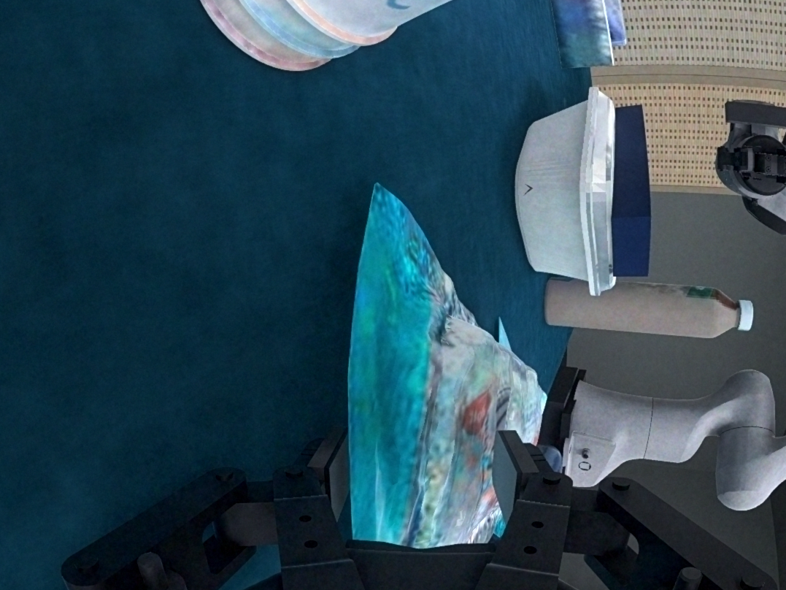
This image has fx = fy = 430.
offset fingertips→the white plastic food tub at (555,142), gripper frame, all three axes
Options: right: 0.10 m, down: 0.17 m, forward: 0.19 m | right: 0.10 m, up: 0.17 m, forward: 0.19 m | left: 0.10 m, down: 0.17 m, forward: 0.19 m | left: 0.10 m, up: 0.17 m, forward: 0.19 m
right: 0.10 m, up: 0.17 m, forward: 0.19 m
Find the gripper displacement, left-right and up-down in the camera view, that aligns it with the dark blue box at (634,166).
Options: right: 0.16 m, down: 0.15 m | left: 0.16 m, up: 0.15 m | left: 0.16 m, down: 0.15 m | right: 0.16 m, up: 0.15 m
right: 0.16 m, up: 0.15 m
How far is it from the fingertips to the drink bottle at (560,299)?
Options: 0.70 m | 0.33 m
0.33 m
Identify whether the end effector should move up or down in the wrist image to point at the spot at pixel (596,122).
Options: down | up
up
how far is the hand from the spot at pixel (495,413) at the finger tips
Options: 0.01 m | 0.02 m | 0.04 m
0.04 m
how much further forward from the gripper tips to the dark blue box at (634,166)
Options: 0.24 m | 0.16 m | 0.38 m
0.16 m
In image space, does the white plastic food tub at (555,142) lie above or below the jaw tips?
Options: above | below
above
